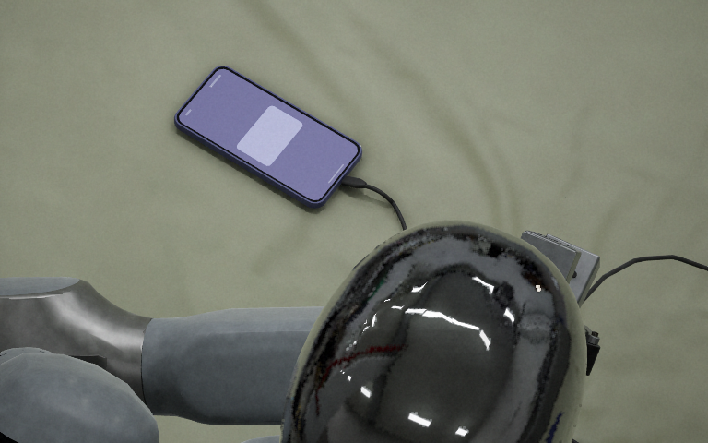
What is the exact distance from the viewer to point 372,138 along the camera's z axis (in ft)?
7.225

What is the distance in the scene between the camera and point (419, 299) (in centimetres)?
104.1

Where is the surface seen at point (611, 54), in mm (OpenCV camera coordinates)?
(249, -161, 2269)

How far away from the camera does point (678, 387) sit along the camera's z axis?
208.7 cm

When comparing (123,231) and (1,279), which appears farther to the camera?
(123,231)

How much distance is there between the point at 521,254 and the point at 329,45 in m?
1.195

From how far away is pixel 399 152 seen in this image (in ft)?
7.205

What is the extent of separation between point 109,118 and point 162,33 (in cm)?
11.0

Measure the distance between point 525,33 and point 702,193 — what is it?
0.237 meters

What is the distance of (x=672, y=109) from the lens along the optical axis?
2.240 metres

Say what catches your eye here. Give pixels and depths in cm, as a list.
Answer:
- smartphone cable (675, 257): 207.0 cm

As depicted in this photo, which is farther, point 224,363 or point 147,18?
point 147,18

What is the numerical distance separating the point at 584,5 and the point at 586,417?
1.472ft

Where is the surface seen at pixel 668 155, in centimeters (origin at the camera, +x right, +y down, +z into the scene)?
(29.7, -6.2, 221.3)

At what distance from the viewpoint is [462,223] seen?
3.587 ft

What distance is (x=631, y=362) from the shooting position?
209.7 cm

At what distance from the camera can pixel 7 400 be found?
1347mm
